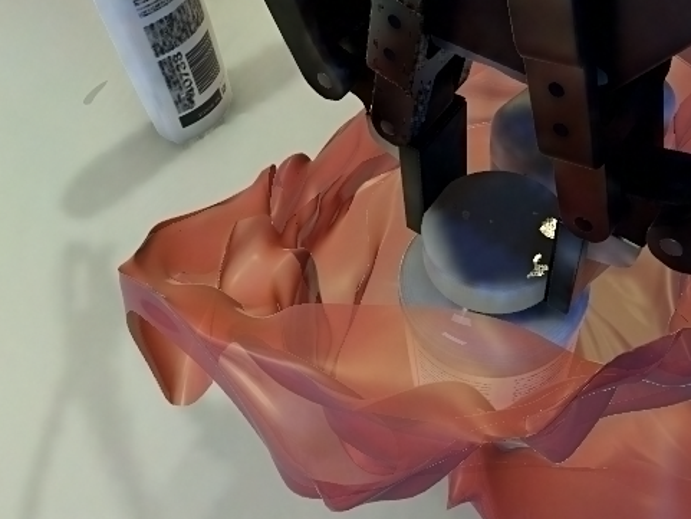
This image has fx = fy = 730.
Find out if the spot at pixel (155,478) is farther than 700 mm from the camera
no
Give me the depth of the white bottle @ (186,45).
343 mm
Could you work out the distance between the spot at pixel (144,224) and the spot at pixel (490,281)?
219 mm
